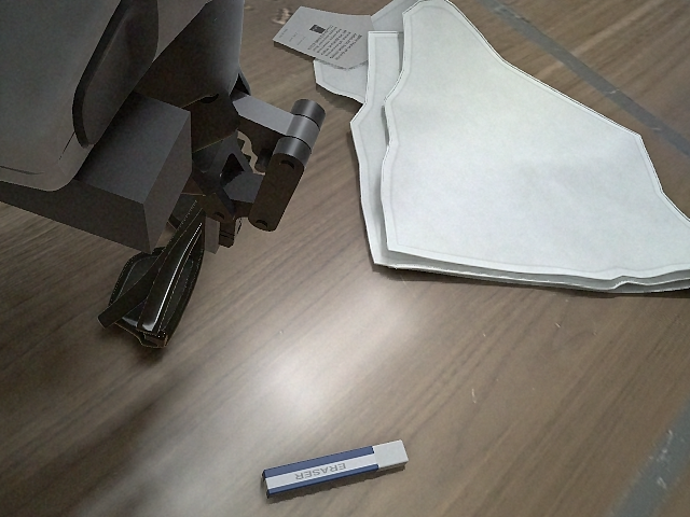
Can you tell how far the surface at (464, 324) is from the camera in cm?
43 centimetres
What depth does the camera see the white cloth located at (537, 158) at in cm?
50 centimetres
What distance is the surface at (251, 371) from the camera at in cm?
38 centimetres
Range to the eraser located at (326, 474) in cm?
35 centimetres
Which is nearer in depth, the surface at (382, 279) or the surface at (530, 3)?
the surface at (382, 279)
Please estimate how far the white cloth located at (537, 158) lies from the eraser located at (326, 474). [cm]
28 centimetres
